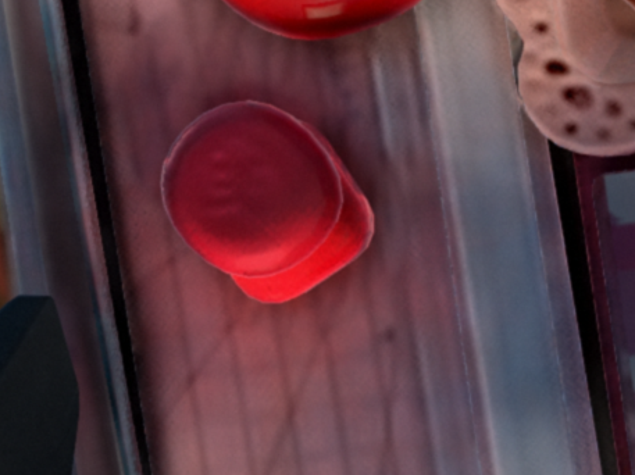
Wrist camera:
Query: Find the distance between the small red cylinder located at (271, 165) and the camera. Report lengths in cm.
Result: 24.9 centimeters
Query: At what distance from the camera does the surface at (496, 343) appear in cm?
Result: 27.1 centimeters
Query: What's the camera depth reading for the surface at (478, 393) in cm?
Result: 27.2 centimeters
Query: Quick check: how far is the surface at (4, 142) from the small red cylinder located at (271, 165) in cm?
Result: 4.9 centimeters
Query: camera to the surface at (382, 327) distance pls
Report lengths in cm.
Result: 27.6 centimeters
Query: Estimate the camera's range to the surface at (577, 440). Report lengths in cm.
Result: 27.0 centimeters
